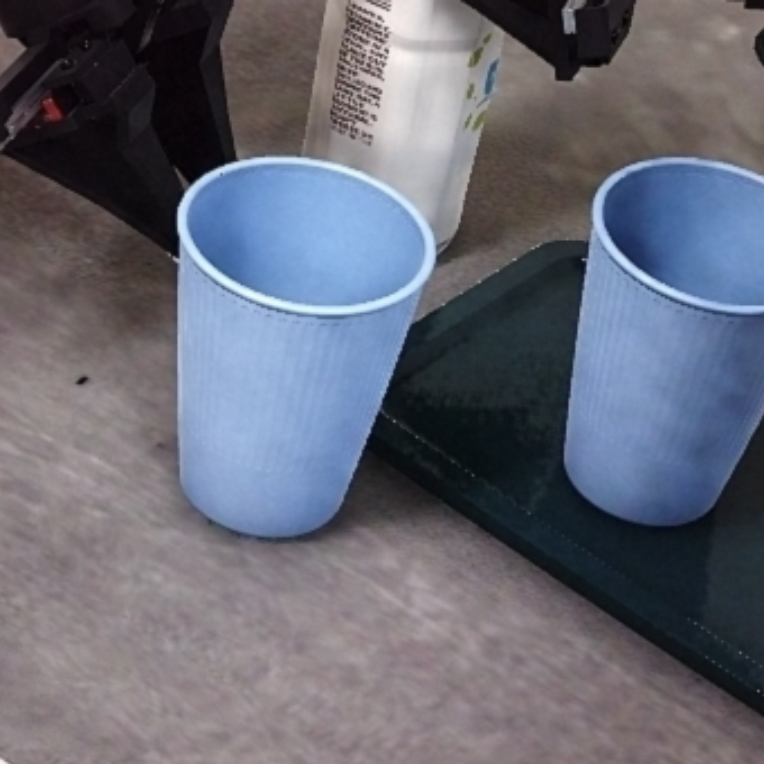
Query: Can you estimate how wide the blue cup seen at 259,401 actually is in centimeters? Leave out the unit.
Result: 7.2
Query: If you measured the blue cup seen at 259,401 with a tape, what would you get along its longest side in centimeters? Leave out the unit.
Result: 12.4
